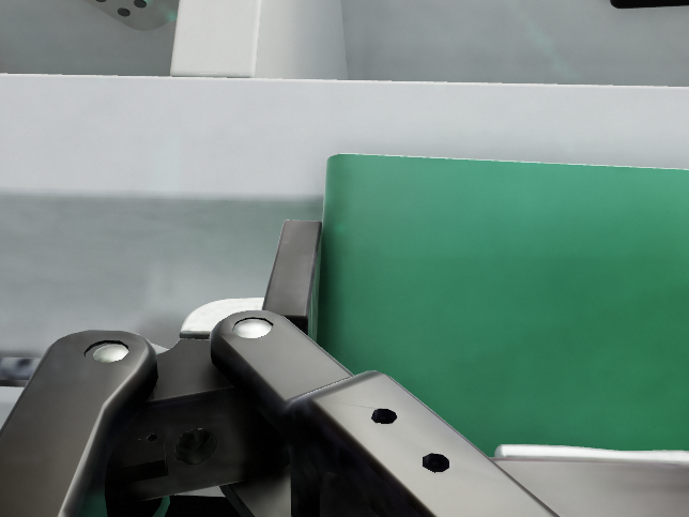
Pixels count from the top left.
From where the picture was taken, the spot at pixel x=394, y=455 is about 8.8 centimeters away.
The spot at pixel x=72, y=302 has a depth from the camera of 26.8 centimeters.
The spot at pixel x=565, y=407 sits 14.2 centimeters from the camera.
